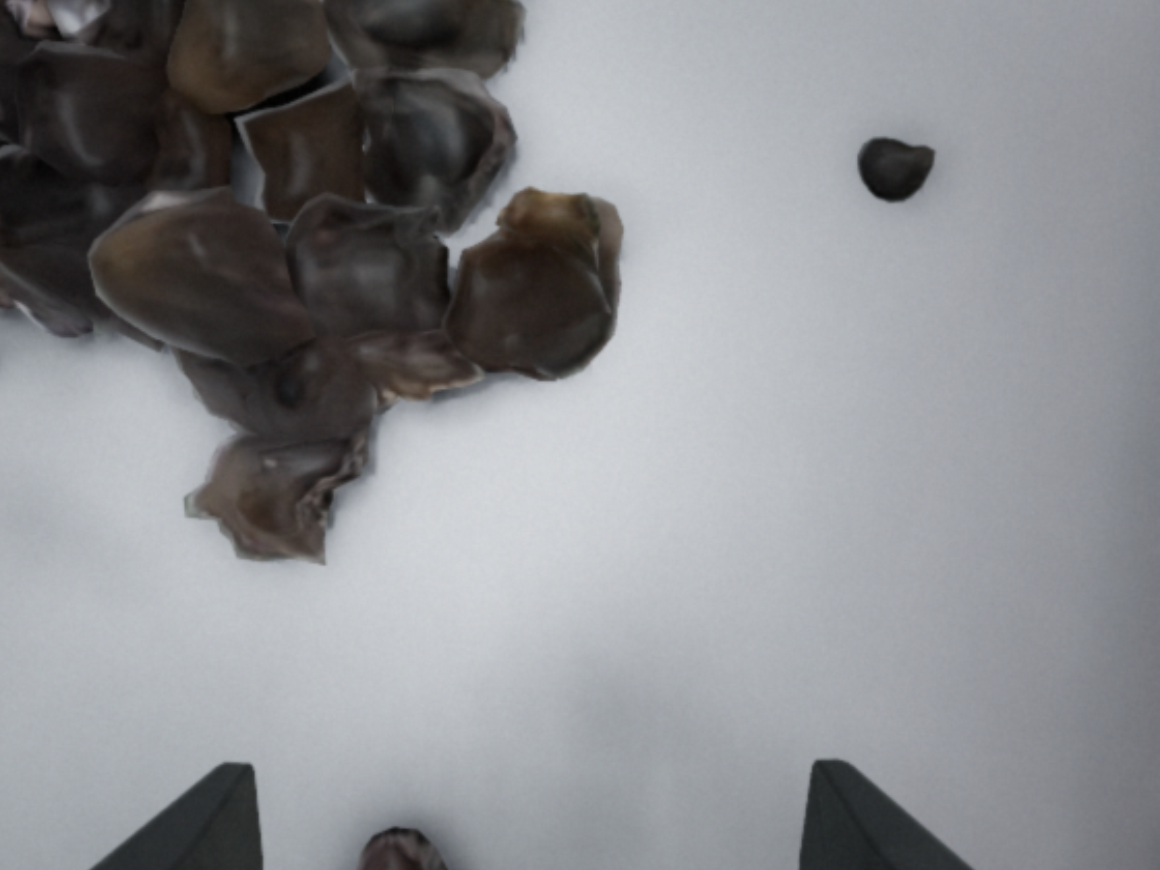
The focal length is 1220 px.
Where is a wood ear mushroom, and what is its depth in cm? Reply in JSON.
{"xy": [13, 77], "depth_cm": 24.0}
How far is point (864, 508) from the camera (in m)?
0.25
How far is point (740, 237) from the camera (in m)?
0.25
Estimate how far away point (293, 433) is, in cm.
23.9
